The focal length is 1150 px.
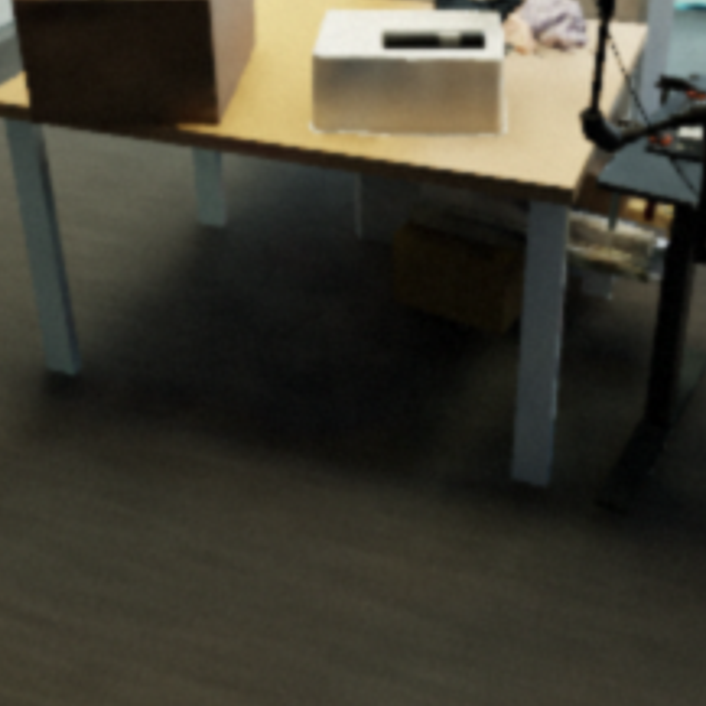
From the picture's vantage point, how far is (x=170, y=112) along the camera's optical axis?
7.324 ft

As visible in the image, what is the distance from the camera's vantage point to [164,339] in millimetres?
2944

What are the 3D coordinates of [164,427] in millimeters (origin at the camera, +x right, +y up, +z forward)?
(-427, -164, 2659)

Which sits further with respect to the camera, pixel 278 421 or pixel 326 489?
pixel 278 421

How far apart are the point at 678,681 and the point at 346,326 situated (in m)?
1.25

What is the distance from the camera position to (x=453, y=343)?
2.91 m

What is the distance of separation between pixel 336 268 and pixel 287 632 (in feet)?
4.19

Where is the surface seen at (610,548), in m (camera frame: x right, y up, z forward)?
(0.506, -0.379, 2.327)

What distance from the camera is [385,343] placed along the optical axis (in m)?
2.91

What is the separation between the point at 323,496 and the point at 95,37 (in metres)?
1.04

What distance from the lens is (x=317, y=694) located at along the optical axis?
206.5cm

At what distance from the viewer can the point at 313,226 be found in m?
3.42

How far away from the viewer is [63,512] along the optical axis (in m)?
2.44

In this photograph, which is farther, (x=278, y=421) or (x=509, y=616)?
(x=278, y=421)

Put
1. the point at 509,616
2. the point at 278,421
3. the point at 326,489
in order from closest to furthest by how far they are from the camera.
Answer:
the point at 509,616 < the point at 326,489 < the point at 278,421

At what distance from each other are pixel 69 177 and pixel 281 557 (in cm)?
185.7

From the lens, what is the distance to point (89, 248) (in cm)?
332.7
